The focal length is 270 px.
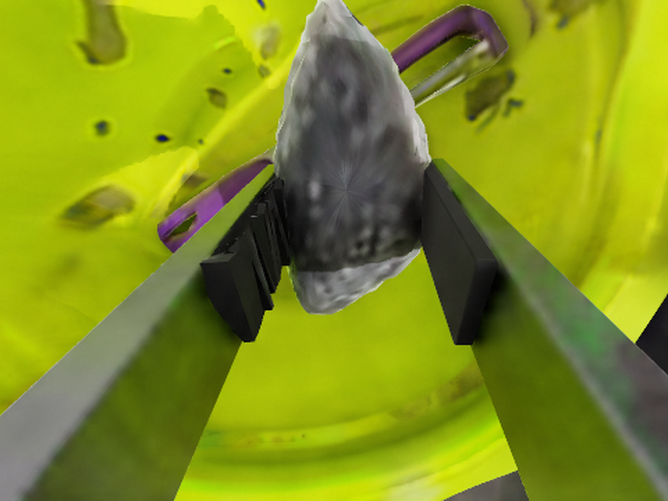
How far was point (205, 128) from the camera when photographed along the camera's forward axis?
6.34 inches

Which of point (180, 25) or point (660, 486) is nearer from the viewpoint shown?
point (660, 486)

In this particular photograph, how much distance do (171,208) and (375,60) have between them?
139mm

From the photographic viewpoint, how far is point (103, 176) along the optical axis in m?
0.137

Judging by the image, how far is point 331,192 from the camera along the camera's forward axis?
67 mm

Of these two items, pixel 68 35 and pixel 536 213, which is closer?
pixel 536 213

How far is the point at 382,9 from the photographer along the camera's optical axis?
12.9cm

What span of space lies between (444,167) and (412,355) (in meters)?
0.072

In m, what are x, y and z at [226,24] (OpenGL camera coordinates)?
(-0.054, 0.115, -0.144)

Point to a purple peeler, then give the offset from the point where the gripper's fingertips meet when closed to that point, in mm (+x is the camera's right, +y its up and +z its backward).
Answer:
(464,24), offset (44, 70, -19)

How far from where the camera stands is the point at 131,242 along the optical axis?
0.141 m

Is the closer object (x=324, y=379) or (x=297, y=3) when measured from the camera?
(x=324, y=379)

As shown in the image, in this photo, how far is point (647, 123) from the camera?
6.8cm

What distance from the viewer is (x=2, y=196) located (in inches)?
4.22

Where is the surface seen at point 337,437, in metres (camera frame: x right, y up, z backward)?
(0.002, -0.058, -0.085)

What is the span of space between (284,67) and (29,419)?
0.178 m

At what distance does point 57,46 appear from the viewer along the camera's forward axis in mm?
117
